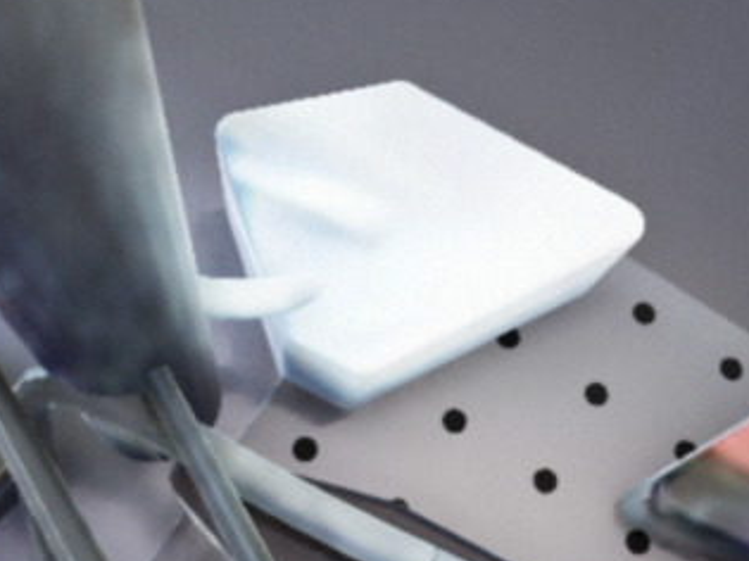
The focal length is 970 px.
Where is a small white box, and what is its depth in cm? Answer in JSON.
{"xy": [419, 253], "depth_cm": 20.0}
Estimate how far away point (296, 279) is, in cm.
19.3
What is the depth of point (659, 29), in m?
0.286
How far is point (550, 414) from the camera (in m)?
0.234
